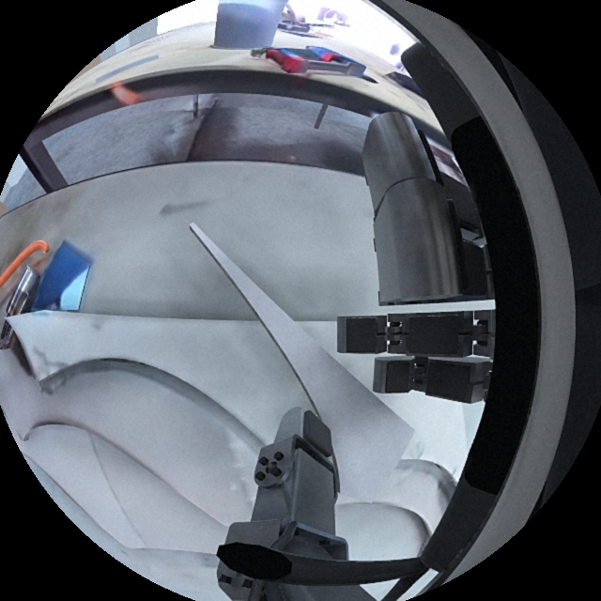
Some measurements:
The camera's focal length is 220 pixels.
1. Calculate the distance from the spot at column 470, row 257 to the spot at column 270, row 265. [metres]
0.163m
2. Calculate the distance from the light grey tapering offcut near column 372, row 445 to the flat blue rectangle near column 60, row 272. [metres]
0.328m
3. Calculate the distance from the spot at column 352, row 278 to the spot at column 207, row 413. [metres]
0.179m
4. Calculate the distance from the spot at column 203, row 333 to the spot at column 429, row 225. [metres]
0.153m
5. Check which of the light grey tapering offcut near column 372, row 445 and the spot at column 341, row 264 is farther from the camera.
The spot at column 341, row 264
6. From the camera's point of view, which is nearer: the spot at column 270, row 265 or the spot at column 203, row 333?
The spot at column 203, row 333
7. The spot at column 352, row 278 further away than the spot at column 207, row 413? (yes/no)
Yes
